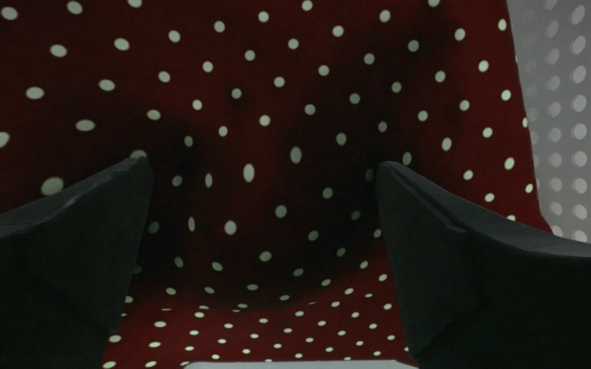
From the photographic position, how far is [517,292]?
0.070 m

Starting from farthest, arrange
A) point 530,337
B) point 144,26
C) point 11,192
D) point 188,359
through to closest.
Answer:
point 188,359 > point 144,26 > point 11,192 > point 530,337

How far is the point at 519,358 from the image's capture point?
7.1 centimetres

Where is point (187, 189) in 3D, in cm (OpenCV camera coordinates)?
(-4.2, 0.2, 16.6)

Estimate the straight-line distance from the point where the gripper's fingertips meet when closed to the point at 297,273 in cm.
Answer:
4.2

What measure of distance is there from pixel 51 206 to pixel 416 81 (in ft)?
0.387

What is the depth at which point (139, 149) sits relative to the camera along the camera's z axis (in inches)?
6.22

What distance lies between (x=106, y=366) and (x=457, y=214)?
157 millimetres

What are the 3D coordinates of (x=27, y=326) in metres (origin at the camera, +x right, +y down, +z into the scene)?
(-0.053, 0.028, 0.085)

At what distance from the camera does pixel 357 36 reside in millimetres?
147

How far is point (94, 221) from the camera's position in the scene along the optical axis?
10.8 centimetres

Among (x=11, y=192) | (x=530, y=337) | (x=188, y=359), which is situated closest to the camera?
(x=530, y=337)

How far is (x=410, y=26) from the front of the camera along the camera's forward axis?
0.143 m

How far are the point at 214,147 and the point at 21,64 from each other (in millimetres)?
64

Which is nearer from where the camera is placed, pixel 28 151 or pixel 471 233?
pixel 471 233

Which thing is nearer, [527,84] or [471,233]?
[471,233]

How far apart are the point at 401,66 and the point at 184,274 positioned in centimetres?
10.5

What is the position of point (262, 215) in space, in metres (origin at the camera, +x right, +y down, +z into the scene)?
(-0.010, 0.010, 0.134)

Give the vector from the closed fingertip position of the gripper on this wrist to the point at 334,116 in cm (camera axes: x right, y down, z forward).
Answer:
(2.4, -1.3, 0.4)

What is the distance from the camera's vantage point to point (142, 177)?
0.460ft

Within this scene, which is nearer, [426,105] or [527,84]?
[426,105]

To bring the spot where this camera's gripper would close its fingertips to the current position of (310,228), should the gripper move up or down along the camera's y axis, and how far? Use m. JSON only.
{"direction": "down", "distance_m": 0.024}

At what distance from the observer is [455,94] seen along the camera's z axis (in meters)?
0.153

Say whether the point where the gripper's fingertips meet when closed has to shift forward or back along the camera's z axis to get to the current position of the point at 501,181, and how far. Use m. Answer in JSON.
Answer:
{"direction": "forward", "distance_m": 0.025}

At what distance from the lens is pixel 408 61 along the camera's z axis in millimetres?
147

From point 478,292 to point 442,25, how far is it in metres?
0.096

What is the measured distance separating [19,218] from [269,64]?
0.309 feet
